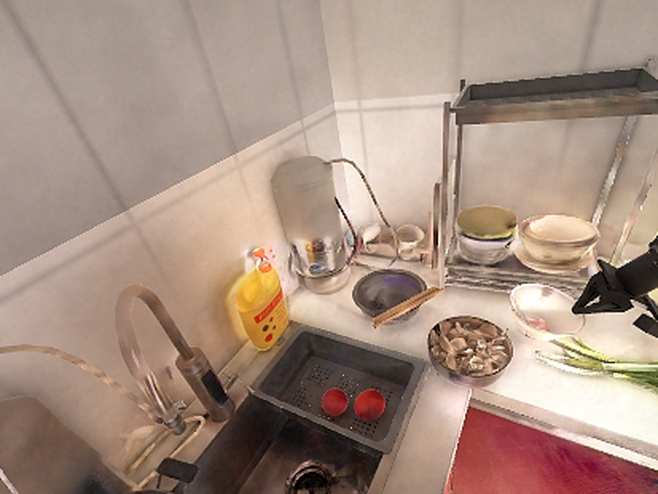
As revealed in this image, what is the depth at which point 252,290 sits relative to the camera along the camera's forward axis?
2.815 feet

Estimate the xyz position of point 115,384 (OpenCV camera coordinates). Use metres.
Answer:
(-0.286, 0.191, 0.448)

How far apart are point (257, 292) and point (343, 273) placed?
346 mm

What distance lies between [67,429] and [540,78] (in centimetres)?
120.9

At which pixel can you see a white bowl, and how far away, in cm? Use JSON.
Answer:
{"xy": [528, 303], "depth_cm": 69.0}

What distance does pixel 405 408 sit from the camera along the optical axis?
0.707m

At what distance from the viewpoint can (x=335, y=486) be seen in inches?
30.49

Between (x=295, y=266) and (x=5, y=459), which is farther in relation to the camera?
(x=295, y=266)

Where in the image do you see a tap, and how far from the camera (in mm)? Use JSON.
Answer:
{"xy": [207, 391], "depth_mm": 708}

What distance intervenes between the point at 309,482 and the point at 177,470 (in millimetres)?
457

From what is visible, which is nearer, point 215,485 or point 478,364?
point 478,364

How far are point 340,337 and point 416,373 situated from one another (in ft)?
0.774

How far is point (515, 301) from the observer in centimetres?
67.5

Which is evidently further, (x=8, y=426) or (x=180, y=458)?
(x=180, y=458)

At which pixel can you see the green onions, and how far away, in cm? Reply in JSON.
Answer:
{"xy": [642, 368], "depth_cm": 66.3}

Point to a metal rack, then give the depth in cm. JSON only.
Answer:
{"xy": [579, 90], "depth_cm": 84.2}

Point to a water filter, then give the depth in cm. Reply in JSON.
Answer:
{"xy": [314, 262], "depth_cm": 105.8}

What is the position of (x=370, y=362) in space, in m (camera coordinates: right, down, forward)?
(0.115, 0.322, 0.886)

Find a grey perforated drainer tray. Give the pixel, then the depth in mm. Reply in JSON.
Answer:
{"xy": [357, 364], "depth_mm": 918}

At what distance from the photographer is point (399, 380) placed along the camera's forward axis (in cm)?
86.0

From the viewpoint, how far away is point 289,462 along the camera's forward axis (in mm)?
844

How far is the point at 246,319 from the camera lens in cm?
86.7

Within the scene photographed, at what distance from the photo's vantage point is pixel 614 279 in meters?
0.555
